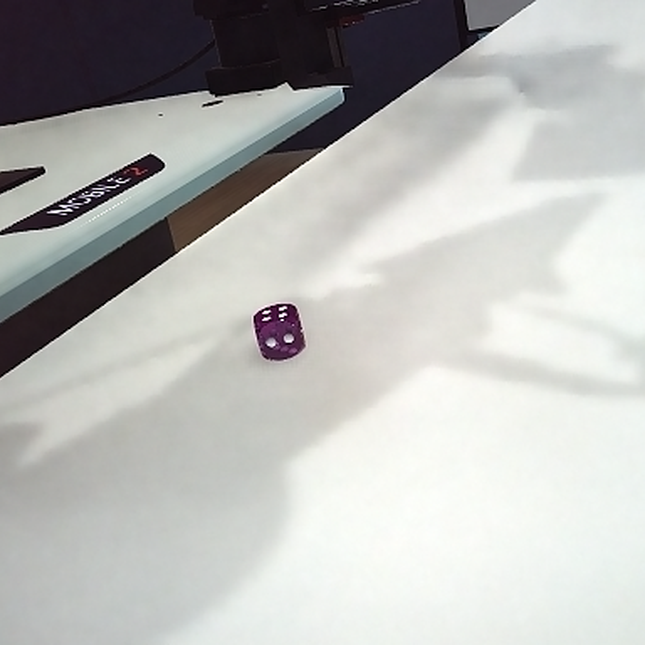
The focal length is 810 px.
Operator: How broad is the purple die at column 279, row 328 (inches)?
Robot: 0.5
